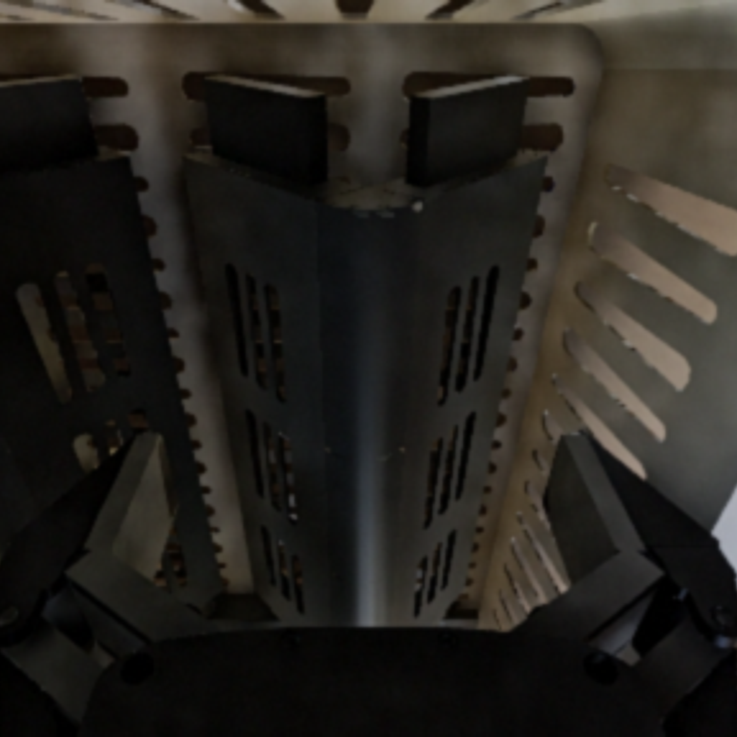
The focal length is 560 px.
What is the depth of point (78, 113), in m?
0.135
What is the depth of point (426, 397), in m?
0.148
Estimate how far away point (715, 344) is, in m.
0.116
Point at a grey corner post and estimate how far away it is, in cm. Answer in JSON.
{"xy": [282, 200], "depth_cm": 12.0}
